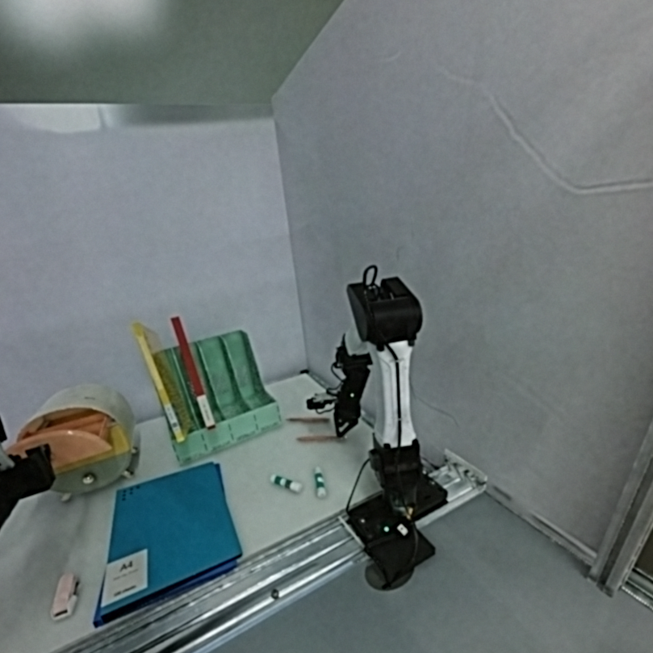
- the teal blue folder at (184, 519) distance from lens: 0.544 m
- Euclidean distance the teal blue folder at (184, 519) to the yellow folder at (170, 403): 0.276 m
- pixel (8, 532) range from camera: 0.546 m
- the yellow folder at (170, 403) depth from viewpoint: 0.688 m
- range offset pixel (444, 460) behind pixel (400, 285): 0.154 m
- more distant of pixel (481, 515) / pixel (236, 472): pixel (236, 472)
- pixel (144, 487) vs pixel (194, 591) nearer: pixel (194, 591)
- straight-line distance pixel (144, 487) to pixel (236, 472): 0.226 m
